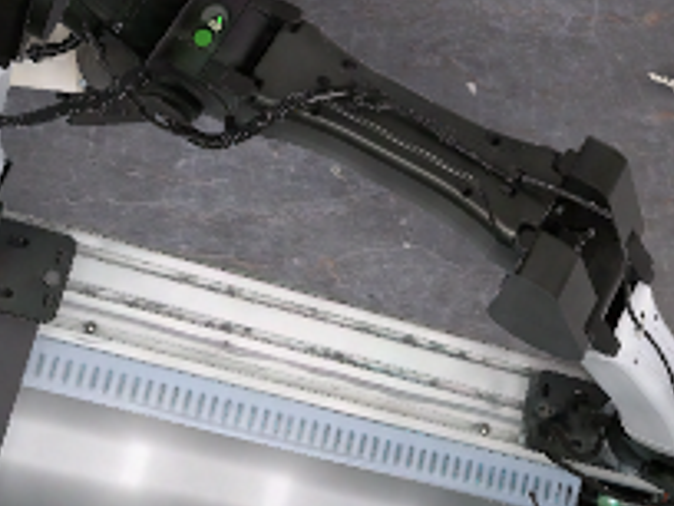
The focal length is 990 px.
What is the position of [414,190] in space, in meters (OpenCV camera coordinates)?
(0.043, -0.036, 0.556)

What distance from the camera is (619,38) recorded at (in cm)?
97.7

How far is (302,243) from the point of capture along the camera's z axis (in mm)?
865

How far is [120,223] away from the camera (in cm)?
82.1

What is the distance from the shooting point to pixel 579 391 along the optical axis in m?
0.896

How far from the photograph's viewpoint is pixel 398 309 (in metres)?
0.885

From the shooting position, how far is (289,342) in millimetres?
861

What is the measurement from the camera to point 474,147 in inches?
21.27

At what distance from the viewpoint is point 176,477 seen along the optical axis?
80.7 centimetres

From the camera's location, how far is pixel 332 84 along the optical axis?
0.548 metres
